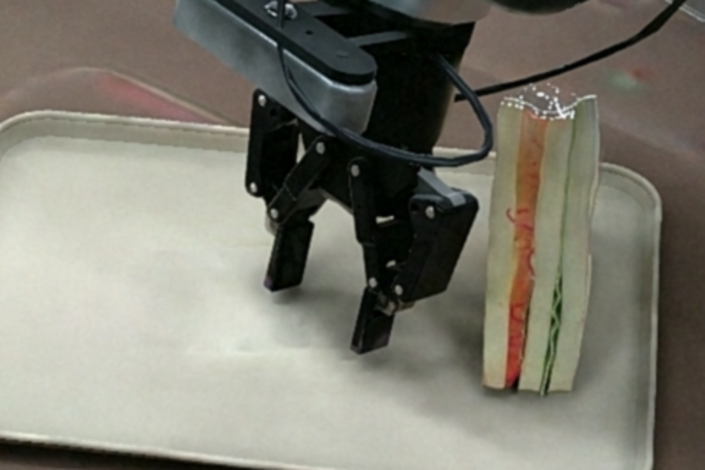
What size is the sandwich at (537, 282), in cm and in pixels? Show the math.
Actual span ≈ 15.5 cm
Edge pixels: (529, 391), (554, 86)
Apparent span = √((554 − 529)² + (391 − 86)²) = 306 px
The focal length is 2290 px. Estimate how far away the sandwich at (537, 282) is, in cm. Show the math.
Distance from the camera = focal length × actual span / apparent span = 2290 × 15.5 / 306 = 116.0 cm
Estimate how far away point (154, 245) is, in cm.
124.2
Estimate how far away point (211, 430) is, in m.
1.13
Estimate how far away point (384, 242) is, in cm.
113.0
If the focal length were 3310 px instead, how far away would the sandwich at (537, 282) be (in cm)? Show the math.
Distance from the camera = focal length × actual span / apparent span = 3310 × 15.5 / 306 = 167.7 cm
